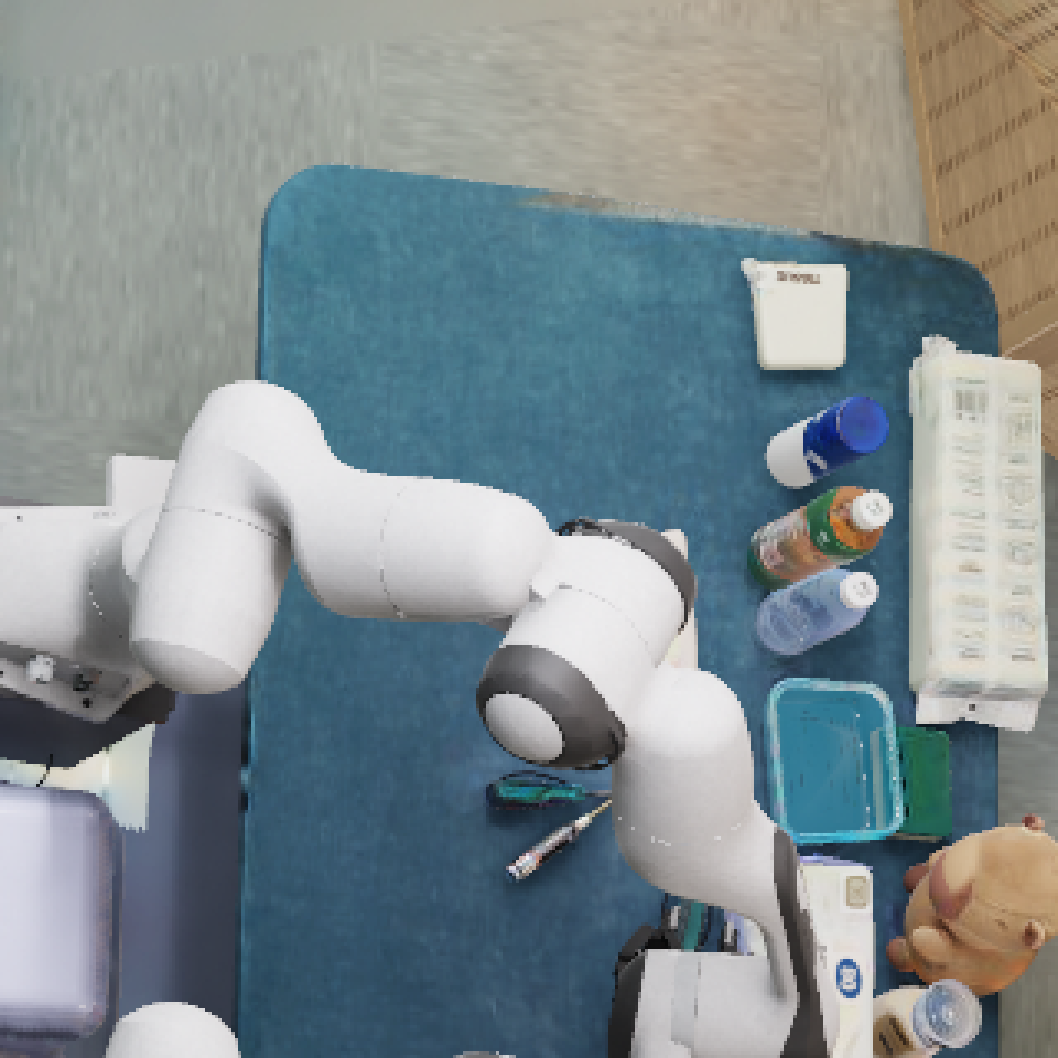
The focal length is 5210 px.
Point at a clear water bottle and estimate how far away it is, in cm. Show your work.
Position in the image: (808, 610)
Edge pixels: (796, 583), (822, 641)
Size in the image = √((822 - 796)² + (641 - 583)²) = 64 px
Real size ≈ 5.5 cm
Distance from the camera = focal length × real size / size in the image = 5210 × 5.5 / 64 = 447.7 cm
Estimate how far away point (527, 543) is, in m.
3.93
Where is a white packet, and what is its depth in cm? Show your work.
Position in the image: (791, 315)
Edge pixels: (793, 264), (793, 369)
Size in the image = 369 - 264 = 105 px
Real size ≈ 9.7 cm
Distance from the camera = focal length × real size / size in the image = 5210 × 9.7 / 105 = 481.3 cm
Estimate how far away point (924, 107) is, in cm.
556.8
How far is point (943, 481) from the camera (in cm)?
466.2
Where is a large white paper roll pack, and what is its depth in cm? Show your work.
Position in the image: (963, 570)
Edge pixels: (978, 354), (978, 724)
Size in the image = 724 - 354 = 370 px
Real size ≈ 33.4 cm
Distance from the camera = focal length × real size / size in the image = 5210 × 33.4 / 370 = 470.3 cm
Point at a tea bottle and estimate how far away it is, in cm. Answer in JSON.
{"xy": [775, 567], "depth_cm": 459.9}
